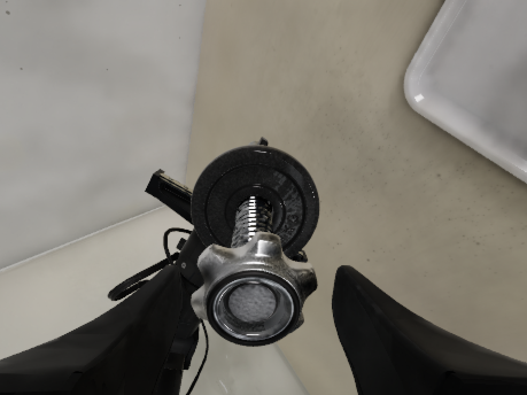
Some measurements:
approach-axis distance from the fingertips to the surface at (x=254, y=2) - 392 mm
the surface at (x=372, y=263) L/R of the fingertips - right
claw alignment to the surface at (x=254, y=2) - 2 mm to the left, then 195 mm up
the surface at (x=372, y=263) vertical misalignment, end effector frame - 152 mm down
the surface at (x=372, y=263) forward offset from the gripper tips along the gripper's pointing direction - 269 mm
